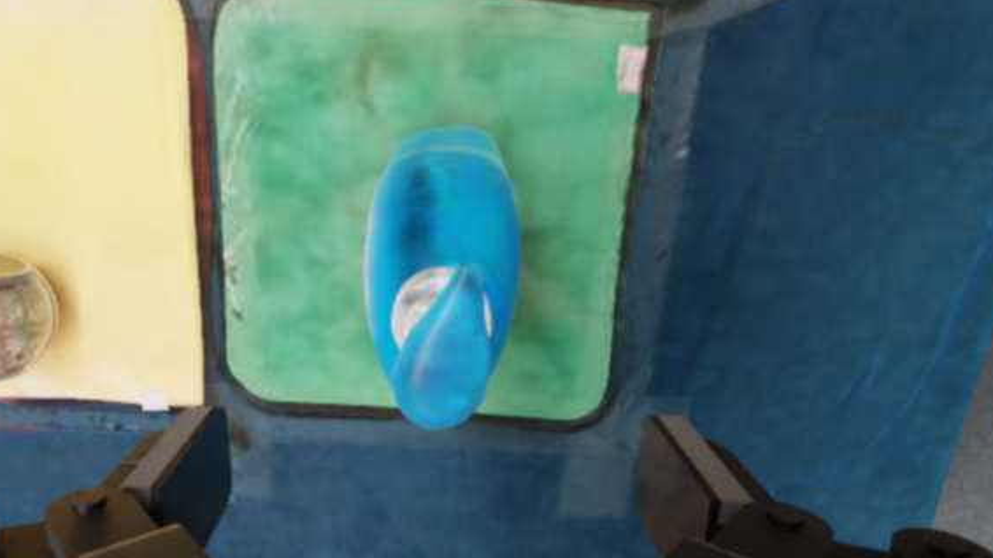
The up/down move of the end effector in its own frame that lines it up with the spot at column 42, row 121 is 0.065 m up.
In image space, the end effector points at the green mat at pixel column 325, row 92 after moving up.
To touch the spot at column 364, row 216, the robot must shift its gripper 0.048 m to the left, 0.004 m up and 0.346 m forward.
